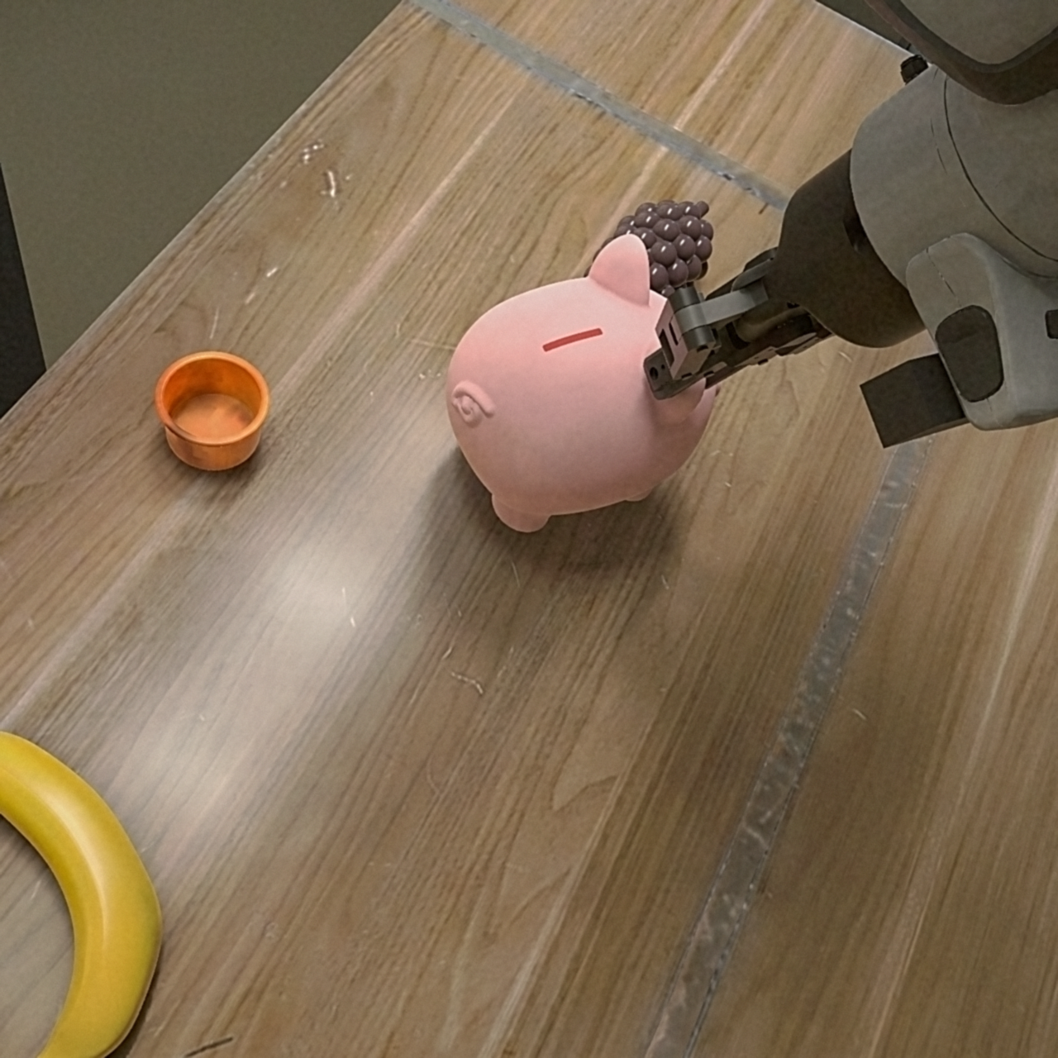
Input: i wonder if the orange cup near (205,427) is wider than 11 centimetres
(Y/N)
Output: N
Input: Report the depth value at the orange cup near (205,427). Measure in centimetres.
Output: 69.8 centimetres
